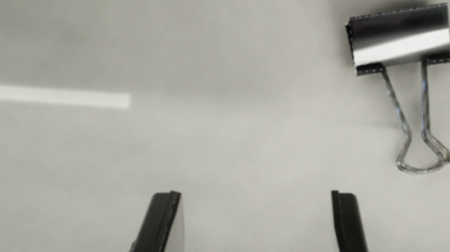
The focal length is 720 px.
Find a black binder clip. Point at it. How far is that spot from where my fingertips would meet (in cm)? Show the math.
Where the fingertips would meet: pixel (256, 230), depth ≈ 17.8 cm
Black binder clip: pixel (392, 40), depth ≈ 23.7 cm
Forward = object depth − fingertip depth = 23.7 − 17.8 = 5.9 cm
Right of the fingertips ≈ 4.3 cm
Down from the fingertips ≈ -4.8 cm
Total distance = √(forward² + right² + down²) = √(5.9² + 4.3² + (-4.8)²) = 8.7 cm
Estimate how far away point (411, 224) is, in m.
0.24
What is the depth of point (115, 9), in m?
0.25
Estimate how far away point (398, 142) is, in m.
0.24
